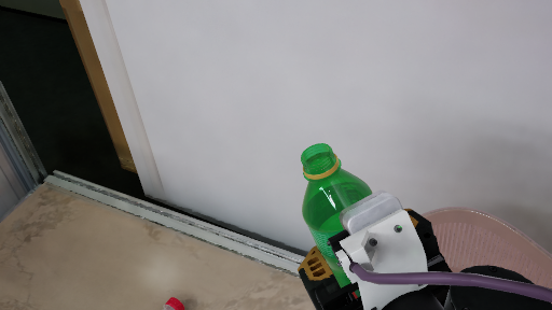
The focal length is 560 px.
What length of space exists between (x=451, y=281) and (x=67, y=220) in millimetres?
1005

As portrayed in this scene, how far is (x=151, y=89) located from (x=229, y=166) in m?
0.201

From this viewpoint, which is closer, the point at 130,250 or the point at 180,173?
the point at 130,250

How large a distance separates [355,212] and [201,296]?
658mm

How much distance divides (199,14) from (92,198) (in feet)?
1.841

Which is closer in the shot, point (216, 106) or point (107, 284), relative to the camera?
point (216, 106)

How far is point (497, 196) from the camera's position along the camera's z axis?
0.778 m

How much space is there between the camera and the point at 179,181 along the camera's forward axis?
1.170m

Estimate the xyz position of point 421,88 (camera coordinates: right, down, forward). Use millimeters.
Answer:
(191, -87, 731)

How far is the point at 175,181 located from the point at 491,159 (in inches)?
26.18

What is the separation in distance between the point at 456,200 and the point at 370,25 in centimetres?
29.7

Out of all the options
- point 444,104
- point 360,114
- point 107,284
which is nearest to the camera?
point 444,104

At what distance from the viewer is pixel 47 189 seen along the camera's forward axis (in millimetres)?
1225

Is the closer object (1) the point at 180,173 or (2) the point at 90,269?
(2) the point at 90,269

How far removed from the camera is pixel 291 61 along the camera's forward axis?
2.667ft

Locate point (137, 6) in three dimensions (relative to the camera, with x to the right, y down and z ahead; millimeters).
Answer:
(-225, -241, 903)

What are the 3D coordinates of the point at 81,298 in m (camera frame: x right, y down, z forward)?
(-0.351, 0.260, 1.004)

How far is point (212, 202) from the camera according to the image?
1.158m

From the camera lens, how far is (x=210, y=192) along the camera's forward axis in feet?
3.728

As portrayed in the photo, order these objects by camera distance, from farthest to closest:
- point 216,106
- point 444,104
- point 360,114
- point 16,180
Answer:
1. point 16,180
2. point 216,106
3. point 360,114
4. point 444,104

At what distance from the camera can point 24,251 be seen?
1.099 m

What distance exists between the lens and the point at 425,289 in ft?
1.379

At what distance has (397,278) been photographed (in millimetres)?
317
